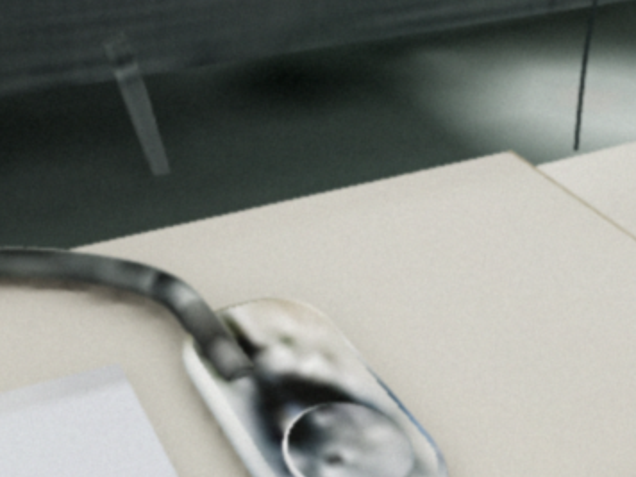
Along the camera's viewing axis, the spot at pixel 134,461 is 9.3 inches out.
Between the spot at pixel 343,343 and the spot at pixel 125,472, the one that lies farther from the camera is the spot at pixel 343,343.
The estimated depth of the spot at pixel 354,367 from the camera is 10.4 inches.
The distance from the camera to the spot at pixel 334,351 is 10.6 inches.
